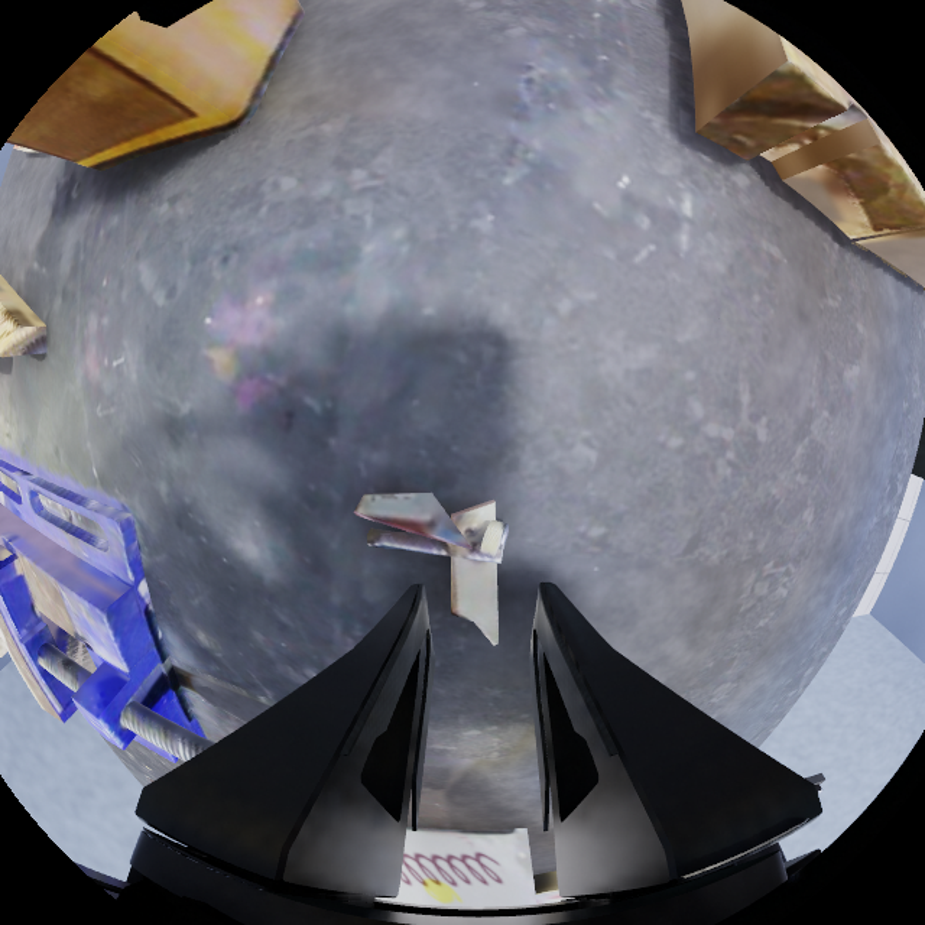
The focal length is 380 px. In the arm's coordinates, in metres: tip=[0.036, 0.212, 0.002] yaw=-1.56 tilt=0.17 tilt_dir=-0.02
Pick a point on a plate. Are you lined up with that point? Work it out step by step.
Plate: at (390, 509)
Going straight down, the gripper lands at: (479, 596)
Gap right in the image ≈ -0.021 m
Gap up in the image ≈ 0.026 m
Image right, in the arm's axes = (cos(yaw), sin(yaw)) = (cos(-1.56), sin(-1.56)) = (0.011, -1.000)
Image up, in the arm's axes = (-sin(yaw), cos(yaw)) = (1.000, 0.011)
Move = gap right × image right + gap up × image up = -0.021 × (0.011, -1.000) + 0.026 × (1.000, 0.011) = (0.026, 0.021) m
Target = tip + move = (0.036, 0.212) + (0.026, 0.021) = (0.062, 0.233) m
Length of the move = √(0.026² + 0.021²) = 0.033 m
Lined up (within 0.02 m)? 0.033 ≥ 0.02, so no
